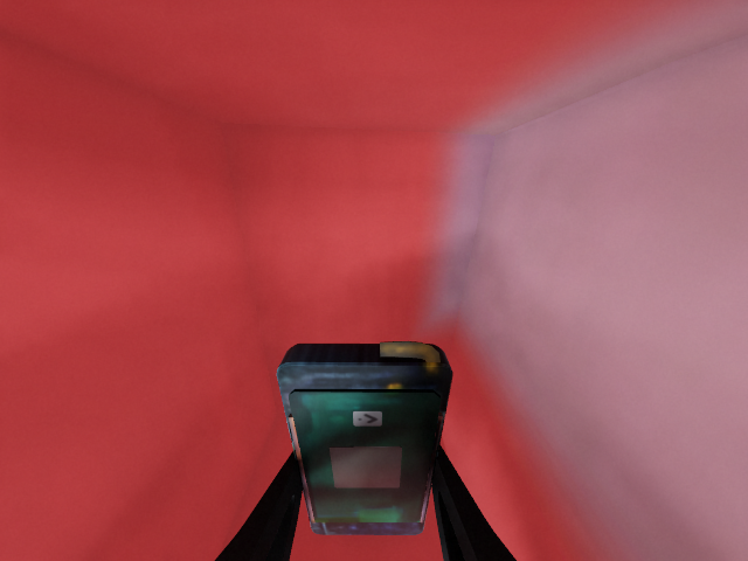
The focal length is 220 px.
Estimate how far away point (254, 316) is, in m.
0.146
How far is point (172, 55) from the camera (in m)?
0.051
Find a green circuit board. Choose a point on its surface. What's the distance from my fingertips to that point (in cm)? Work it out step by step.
Where the fingertips would meet: at (366, 451), depth ≈ 9.9 cm
Green circuit board: at (382, 403), depth ≈ 7.3 cm
Forward = object depth - fingertip depth = 7.3 - 9.9 = -2.6 cm
Right of the fingertips ≈ 0.6 cm
Down from the fingertips ≈ -3.6 cm
Distance = √(forward² + right² + down²) = √((-2.6)² + 0.6² + (-3.6)²) = 4.5 cm
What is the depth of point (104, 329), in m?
0.063
